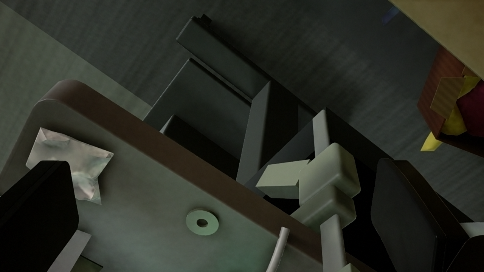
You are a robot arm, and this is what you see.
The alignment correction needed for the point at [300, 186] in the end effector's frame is 0.049 m right and 0.093 m down.
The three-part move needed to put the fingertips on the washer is 0.020 m left, 0.088 m down and 0.097 m forward.
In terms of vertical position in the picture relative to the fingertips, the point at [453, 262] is further down.
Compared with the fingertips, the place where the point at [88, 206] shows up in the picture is lower.
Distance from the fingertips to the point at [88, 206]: 0.159 m.
